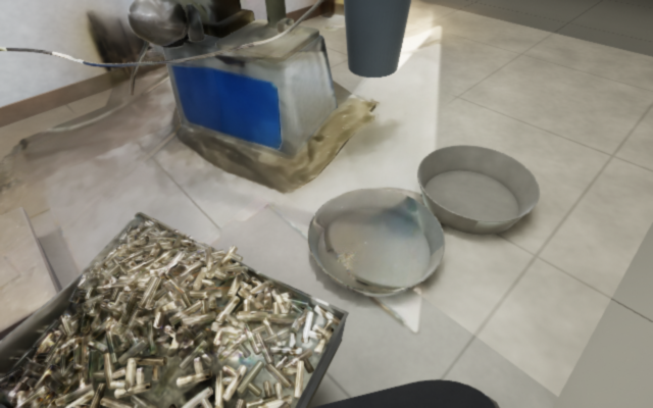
3D distance between the round pan at (483,196) and the black bin at (13,352): 115.2 cm
depth offset the round pan at (483,196) relative to the small metal cylinders at (236,344): 60.8 cm
the black bin at (13,352) depth: 59.3 cm
